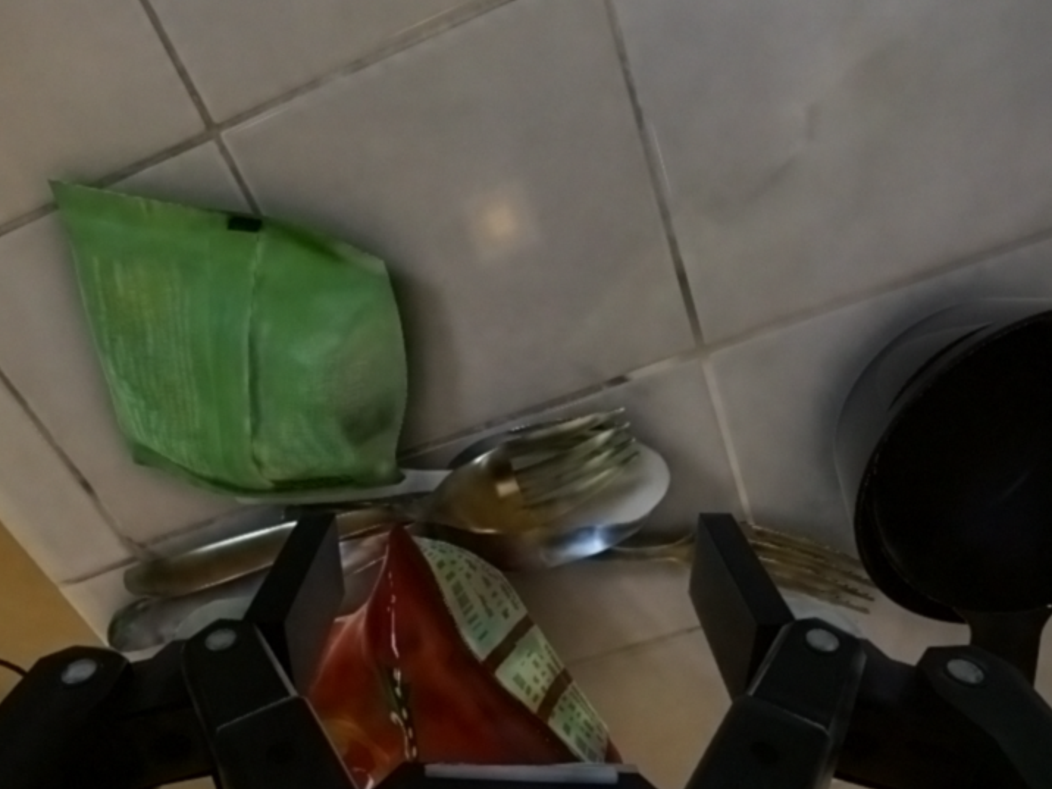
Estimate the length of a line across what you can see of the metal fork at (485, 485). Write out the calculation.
Real size ≈ 2.5 cm
Opposite edges: (477, 458), (501, 533)
Apparent size = √((501 − 477)² + (533 − 458)²) = 79 px
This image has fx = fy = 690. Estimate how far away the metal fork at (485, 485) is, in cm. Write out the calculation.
Distance from the camera = focal length × real size / apparent size = 690 × 2.5 / 79 = 21.8 cm
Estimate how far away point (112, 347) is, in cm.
20.3
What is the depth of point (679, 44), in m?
0.182
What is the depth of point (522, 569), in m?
0.241
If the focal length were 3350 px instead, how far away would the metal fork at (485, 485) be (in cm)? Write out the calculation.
Distance from the camera = focal length × real size / apparent size = 3350 × 2.5 / 79 = 106.0 cm
